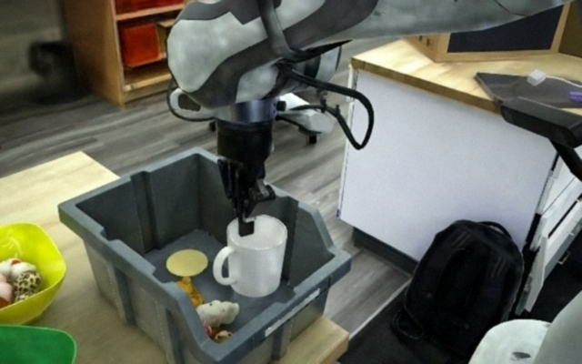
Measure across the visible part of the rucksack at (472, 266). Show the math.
True size ≈ 48.9 cm
Edge pixels: (439, 344), (492, 222)
Apparent size = sqrt((492 - 439)^2 + (344 - 222)^2) = 133 px
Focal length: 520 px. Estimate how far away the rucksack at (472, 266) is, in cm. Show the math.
Distance = focal length * true size / apparent size = 520 * 48.9 / 133 = 191.2 cm
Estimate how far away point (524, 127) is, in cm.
74.6
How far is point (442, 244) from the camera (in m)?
1.862
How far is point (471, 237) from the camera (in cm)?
179.7
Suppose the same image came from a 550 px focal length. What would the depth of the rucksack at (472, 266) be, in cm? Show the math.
Distance = focal length * true size / apparent size = 550 * 48.9 / 133 = 202.2 cm
